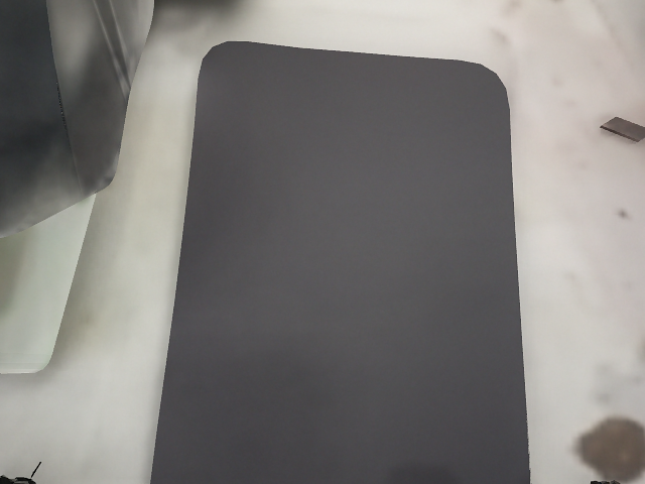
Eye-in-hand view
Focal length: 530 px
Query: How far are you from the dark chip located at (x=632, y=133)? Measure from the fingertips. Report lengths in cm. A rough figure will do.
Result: 11
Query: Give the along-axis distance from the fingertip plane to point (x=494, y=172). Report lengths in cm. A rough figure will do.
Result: 5
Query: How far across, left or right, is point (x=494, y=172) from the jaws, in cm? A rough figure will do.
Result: right by 4
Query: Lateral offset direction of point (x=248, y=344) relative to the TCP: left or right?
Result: left
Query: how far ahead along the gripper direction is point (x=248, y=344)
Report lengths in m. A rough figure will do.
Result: 0.03
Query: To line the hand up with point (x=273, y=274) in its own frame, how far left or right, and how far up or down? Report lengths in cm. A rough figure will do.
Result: left by 1, up by 3
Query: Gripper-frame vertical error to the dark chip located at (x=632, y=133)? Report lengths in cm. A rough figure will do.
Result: up by 6
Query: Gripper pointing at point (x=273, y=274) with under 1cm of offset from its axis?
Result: nope
